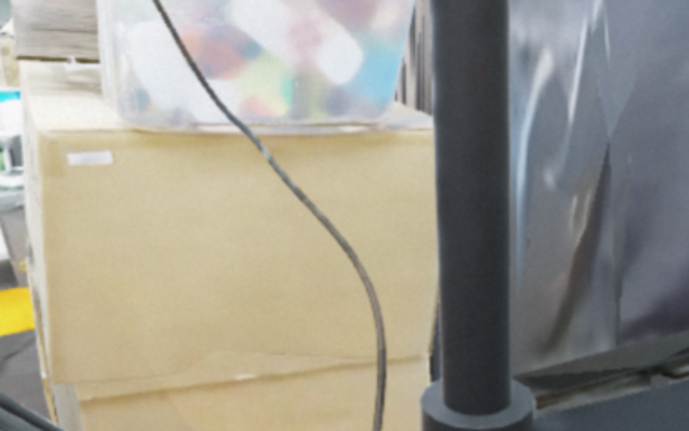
camera depth of the spot at (503, 430) (centimetres) ... 40
the spot at (171, 178) distance to camera (centimetres) ... 105
the spot at (214, 267) depth estimate (centimetres) ... 111
